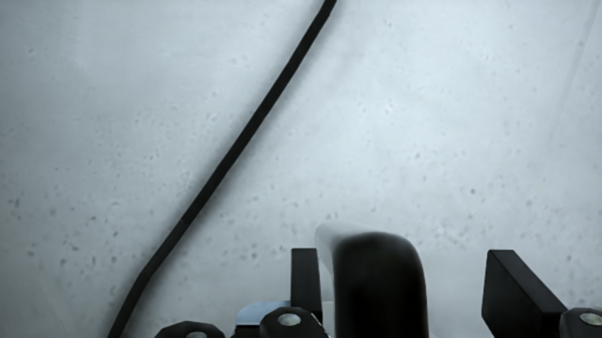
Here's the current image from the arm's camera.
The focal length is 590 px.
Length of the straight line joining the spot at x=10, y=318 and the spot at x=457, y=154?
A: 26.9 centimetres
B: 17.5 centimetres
A
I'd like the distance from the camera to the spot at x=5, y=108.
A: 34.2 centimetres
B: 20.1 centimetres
A
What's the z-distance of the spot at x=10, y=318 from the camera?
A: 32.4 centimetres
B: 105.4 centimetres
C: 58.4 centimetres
A
